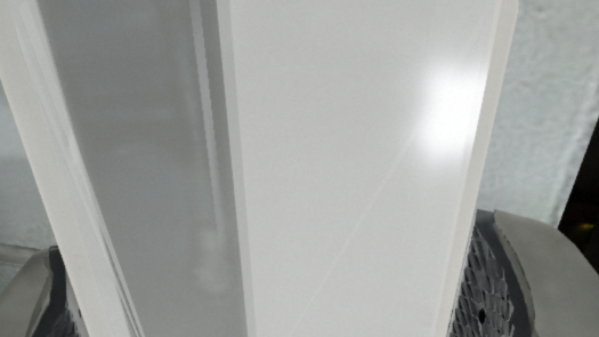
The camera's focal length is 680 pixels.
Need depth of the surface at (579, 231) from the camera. Roughly 31.0 cm
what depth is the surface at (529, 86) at Roughly 11.0 cm
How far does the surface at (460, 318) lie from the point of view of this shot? Roughly 9.9 cm
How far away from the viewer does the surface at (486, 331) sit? Roughly 8.9 cm
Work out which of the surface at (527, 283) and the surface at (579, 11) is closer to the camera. The surface at (527, 283)
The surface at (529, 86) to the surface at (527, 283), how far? Roughly 4.2 cm
